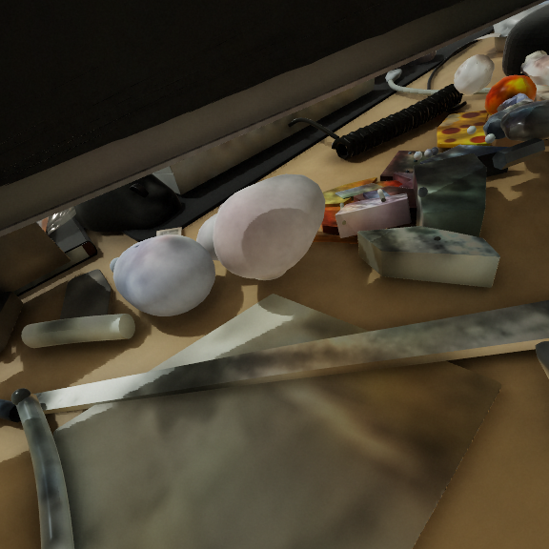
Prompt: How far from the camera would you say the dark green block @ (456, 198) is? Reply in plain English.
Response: The depth of the dark green block @ (456, 198) is 198mm.

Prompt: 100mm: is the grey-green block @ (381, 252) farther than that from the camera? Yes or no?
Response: Yes.

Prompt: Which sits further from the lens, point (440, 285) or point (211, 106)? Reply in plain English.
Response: Between point (440, 285) and point (211, 106), the one that lies farther from the camera is point (440, 285).

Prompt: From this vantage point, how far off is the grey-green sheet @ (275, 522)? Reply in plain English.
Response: The grey-green sheet @ (275, 522) sits 110mm from the camera.

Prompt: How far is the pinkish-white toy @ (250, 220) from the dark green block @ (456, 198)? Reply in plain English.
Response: A string stretched from the pinkish-white toy @ (250, 220) to the dark green block @ (456, 198) would measure 118mm.

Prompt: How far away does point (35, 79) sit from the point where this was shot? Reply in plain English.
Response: From the viewpoint of this photo, point (35, 79) is 113mm away.

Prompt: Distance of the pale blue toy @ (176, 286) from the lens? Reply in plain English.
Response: Measured from the camera, the pale blue toy @ (176, 286) is 185mm away.

